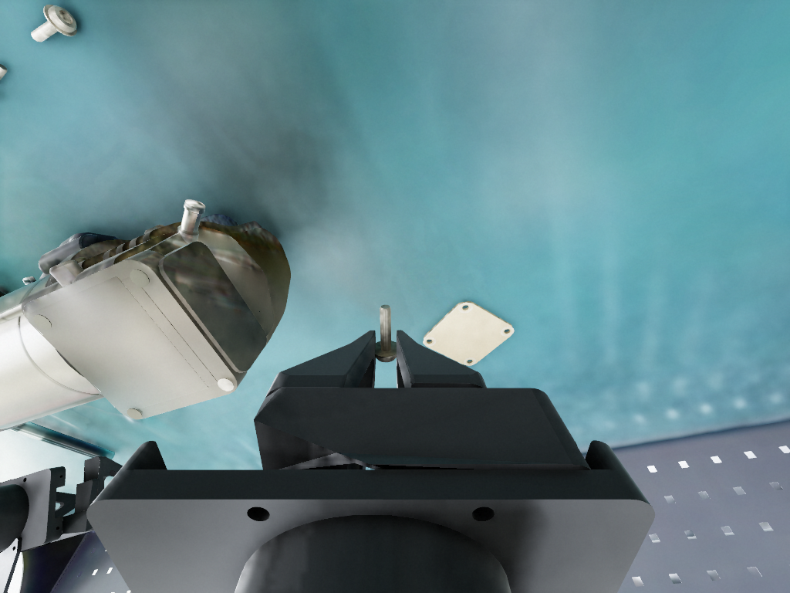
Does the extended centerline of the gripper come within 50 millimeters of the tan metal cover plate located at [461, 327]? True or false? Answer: False.
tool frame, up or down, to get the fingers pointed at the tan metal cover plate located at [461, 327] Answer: Down.
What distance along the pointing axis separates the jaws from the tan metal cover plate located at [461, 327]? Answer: Approximately 14.7 centimeters.
